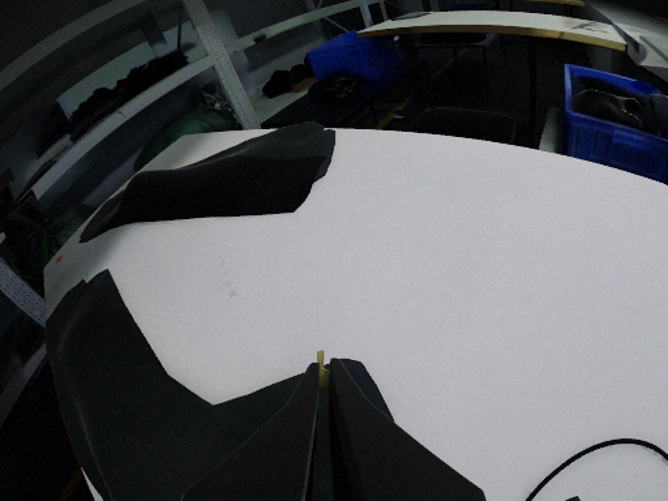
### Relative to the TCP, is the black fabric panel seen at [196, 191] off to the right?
no

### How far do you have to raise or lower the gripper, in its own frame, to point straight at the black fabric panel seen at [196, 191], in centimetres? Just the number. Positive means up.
1.6

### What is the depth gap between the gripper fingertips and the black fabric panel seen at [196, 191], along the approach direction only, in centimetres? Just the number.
32.4

